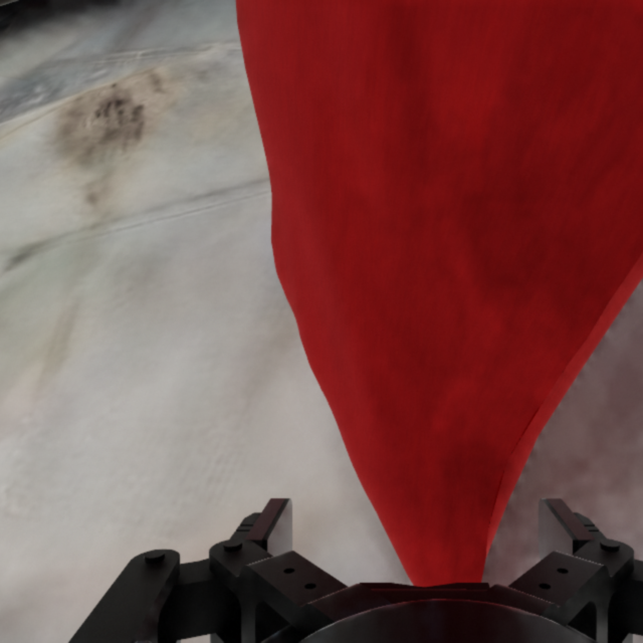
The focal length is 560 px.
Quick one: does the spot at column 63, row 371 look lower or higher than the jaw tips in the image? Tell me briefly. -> In the image, the spot at column 63, row 371 appears higher than the jaw tips.
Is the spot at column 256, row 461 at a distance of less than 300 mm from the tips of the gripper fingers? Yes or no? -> yes
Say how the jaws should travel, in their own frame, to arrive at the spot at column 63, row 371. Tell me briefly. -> Shift 222 mm left, 33 mm up and 163 mm forward.
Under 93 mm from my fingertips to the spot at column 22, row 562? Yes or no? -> no
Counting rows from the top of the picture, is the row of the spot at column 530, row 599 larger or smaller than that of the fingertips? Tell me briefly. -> The row number is larger for the spot at column 530, row 599.
